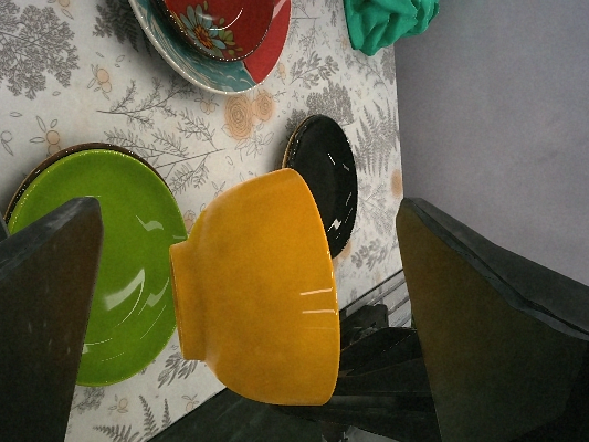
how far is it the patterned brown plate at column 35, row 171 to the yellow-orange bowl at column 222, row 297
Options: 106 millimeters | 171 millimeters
171 millimeters
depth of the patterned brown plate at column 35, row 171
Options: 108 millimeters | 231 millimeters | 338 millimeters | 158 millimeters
338 millimeters
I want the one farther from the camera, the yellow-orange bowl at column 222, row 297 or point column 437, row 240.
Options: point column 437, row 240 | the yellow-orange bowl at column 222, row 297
the yellow-orange bowl at column 222, row 297
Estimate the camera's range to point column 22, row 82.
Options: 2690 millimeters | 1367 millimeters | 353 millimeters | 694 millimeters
353 millimeters
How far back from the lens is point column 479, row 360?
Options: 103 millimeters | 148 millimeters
103 millimeters
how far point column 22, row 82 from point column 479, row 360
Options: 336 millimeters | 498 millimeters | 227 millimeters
336 millimeters
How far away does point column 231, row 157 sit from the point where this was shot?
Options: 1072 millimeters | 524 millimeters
524 millimeters
